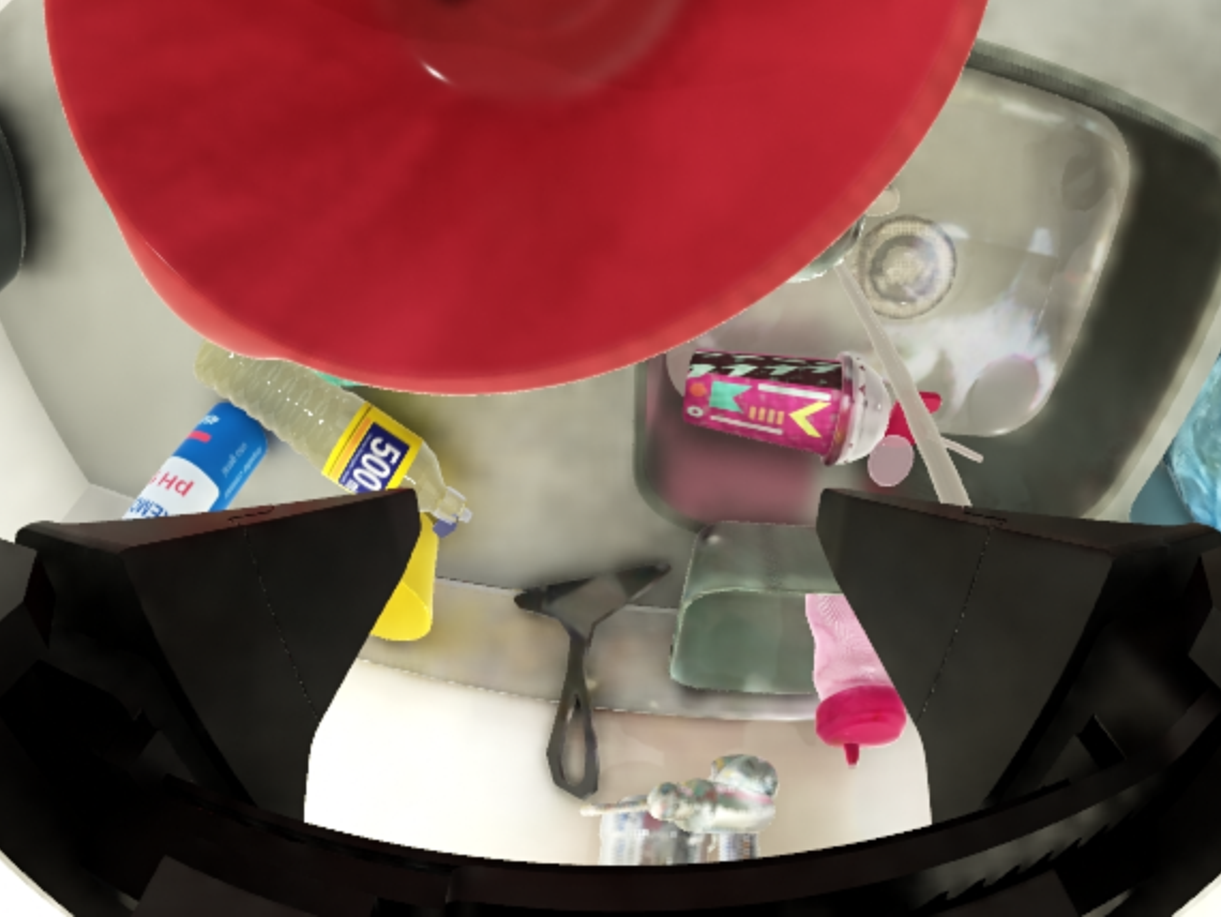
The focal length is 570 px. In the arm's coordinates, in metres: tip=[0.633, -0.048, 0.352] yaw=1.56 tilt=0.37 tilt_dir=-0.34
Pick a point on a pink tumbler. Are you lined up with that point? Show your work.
Pink tumbler: pixel (785, 397)
Where the gripper would land: (678, 156)
Error right in the image ≈ 0.089 m
Error up in the image ≈ -0.156 m
Image right, in the arm's axes = (cos(yaw), sin(yaw)) = (cos(1.56), sin(1.56)) = (0.011, 1.000)
Image up, in the arm's axes = (-sin(yaw), cos(yaw)) = (-1.000, 0.011)
Move = error right × image right + error up × image up = 0.089 × (0.011, 1.000) + (-0.156) × (-1.000, 0.011) = (0.157, 0.087) m
Target = tip + move = (0.633, -0.048) + (0.157, 0.087) = (0.790, 0.039) m
Length of the move = √(0.157² + 0.087²) = 0.179 m
Lined up (within 0.02 m)? 0.179 ≥ 0.02, so no
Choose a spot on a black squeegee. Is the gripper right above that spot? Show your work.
Black squeegee: pixel (609, 590)
Where the gripper would land: (678, 156)
Error right in the image ≈ -0.031 m
Error up in the image ≈ -0.294 m
Image right, in the arm's axes = (cos(yaw), sin(yaw)) = (cos(1.56), sin(1.56)) = (0.011, 1.000)
Image up, in the arm's axes = (-sin(yaw), cos(yaw)) = (-1.000, 0.011)
Move = error right × image right + error up × image up = -0.031 × (0.011, 1.000) + (-0.294) × (-1.000, 0.011) = (0.294, -0.034) m
Target = tip + move = (0.633, -0.048) + (0.294, -0.034) = (0.927, -0.082) m
Length of the move = √(0.294² + (-0.034)²) = 0.296 m
Lined up (within 0.02 m)? 0.296 ≥ 0.02, so no
